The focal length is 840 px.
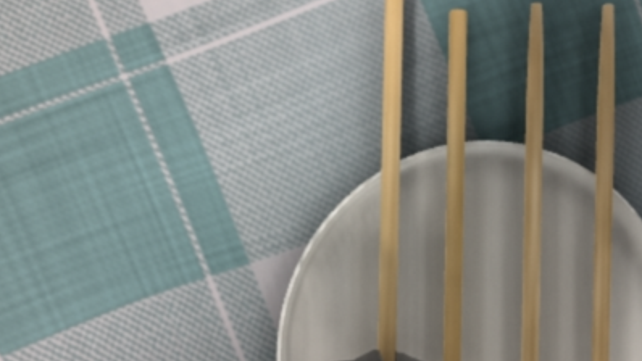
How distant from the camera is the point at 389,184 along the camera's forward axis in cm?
22.1

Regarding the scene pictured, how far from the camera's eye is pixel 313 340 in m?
0.243

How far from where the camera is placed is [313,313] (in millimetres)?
243

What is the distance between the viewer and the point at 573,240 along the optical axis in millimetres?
251

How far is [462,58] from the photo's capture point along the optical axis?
0.234 meters

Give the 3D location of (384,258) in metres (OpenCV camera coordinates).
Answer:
(0.017, 0.021, 0.221)

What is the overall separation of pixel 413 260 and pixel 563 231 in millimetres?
48

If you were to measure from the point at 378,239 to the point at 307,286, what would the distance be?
25 millimetres

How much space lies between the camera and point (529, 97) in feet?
0.777

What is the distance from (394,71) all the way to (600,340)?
0.099m

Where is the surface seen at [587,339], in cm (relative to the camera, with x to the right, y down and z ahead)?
(8.2, 4.9, 25.1)

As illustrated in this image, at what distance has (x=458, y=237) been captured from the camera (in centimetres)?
23.3

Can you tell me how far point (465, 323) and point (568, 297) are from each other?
0.034 m

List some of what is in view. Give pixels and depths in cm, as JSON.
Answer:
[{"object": "wooden chopstick", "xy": [392, 163], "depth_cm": 22.1}]

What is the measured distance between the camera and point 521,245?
0.818ft
